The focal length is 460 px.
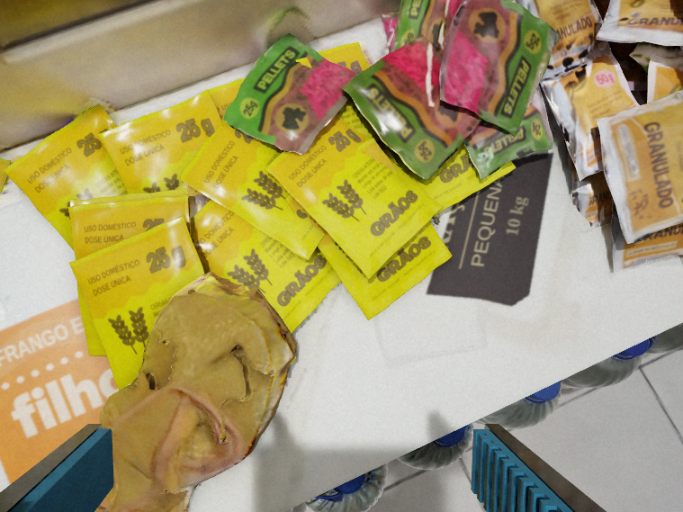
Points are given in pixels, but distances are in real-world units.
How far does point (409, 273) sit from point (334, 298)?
0.058 meters

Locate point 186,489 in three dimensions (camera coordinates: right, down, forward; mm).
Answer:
(-98, 149, 275)

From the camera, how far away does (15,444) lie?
0.918 feet

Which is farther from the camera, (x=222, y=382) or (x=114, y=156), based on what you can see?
(x=114, y=156)

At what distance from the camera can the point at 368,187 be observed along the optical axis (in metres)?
0.326

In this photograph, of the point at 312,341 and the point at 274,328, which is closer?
the point at 274,328

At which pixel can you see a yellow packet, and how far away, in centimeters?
(352, 192), 32.1 centimeters

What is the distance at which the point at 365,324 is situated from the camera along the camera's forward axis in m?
0.336

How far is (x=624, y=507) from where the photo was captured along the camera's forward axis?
3.222ft

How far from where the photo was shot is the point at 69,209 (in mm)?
290

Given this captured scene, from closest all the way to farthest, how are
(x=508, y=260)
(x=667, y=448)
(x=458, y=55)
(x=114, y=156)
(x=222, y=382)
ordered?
(x=222, y=382), (x=114, y=156), (x=458, y=55), (x=508, y=260), (x=667, y=448)

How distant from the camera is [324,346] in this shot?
32.8 cm

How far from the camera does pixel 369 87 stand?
1.100 feet

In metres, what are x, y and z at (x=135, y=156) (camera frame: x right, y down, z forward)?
(-0.140, -0.067, 0.306)

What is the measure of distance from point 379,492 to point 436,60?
2.002ft

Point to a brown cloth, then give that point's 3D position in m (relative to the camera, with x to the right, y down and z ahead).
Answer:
(221, 404), at (-0.074, 0.092, 0.274)

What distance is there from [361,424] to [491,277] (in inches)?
5.76

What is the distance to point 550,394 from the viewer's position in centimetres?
70.8

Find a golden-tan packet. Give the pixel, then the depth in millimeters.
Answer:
[682, 154], 344 millimeters

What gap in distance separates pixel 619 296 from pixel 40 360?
0.426 m
